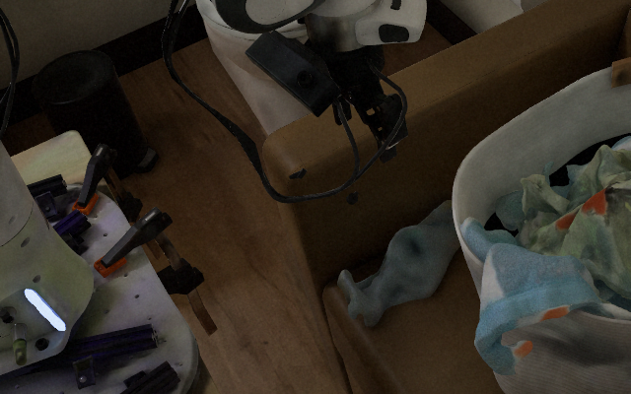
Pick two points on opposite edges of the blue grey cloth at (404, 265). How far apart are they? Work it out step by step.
True size ≈ 10.3 cm
Endpoints: (390, 242), (426, 298)
Size in the image = sqrt((426 - 390)^2 + (298 - 242)^2) = 67 px
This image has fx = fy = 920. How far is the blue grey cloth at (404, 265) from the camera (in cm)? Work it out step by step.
Distance = focal length * true size / size in the image = 920 * 10.3 / 67 = 141.4 cm
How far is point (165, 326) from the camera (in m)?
1.055
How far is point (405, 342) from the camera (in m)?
1.331
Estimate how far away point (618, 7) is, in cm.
136.7
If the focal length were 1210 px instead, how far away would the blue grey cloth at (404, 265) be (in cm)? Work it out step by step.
Distance = focal length * true size / size in the image = 1210 * 10.3 / 67 = 186.0 cm
